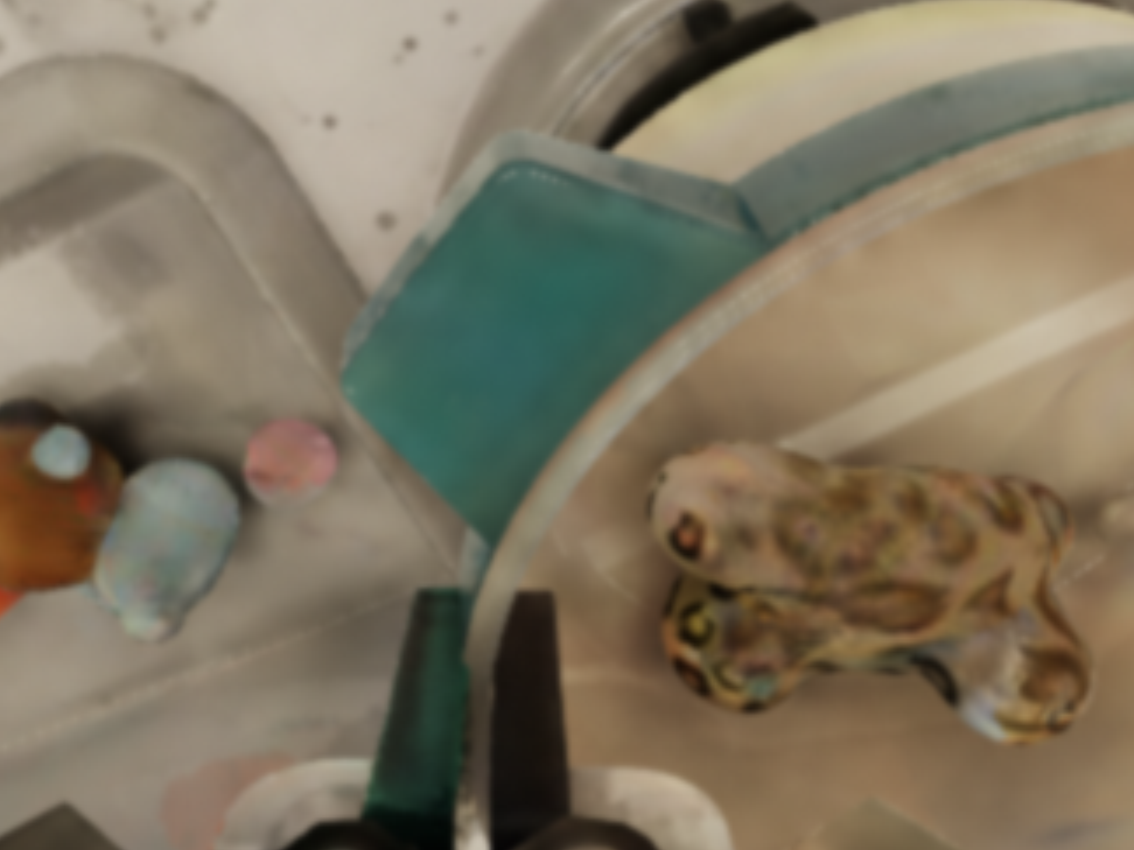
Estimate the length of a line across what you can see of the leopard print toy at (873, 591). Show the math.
True size: about 5.3 cm
Edge pixels: (682, 570), (1066, 613)
Apparent size = sqrt((1066 - 682)^2 + (613 - 570)^2) = 386 px
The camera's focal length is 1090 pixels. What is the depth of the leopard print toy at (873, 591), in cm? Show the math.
Depth = focal length * true size / apparent size = 1090 * 5.3 / 386 = 15.0 cm
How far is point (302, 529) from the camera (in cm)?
29.0
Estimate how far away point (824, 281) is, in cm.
14.8
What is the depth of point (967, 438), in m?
0.165
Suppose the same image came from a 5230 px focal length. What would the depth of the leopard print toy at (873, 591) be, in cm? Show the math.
Depth = focal length * true size / apparent size = 5230 * 5.3 / 386 = 71.8 cm
